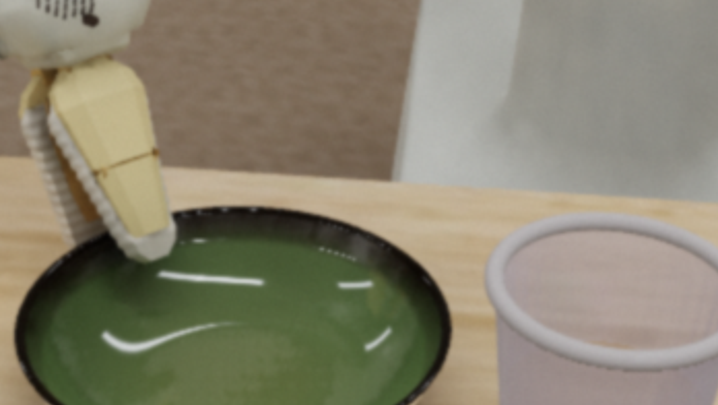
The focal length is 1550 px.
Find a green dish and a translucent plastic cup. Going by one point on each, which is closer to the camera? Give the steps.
Green dish: pixel (294, 333), depth ~ 76.6 cm
Translucent plastic cup: pixel (640, 335), depth ~ 67.5 cm
Depths: 67.5 < 76.6
Answer: translucent plastic cup
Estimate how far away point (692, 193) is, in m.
1.223
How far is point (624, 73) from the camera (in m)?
1.161
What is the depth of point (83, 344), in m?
0.734
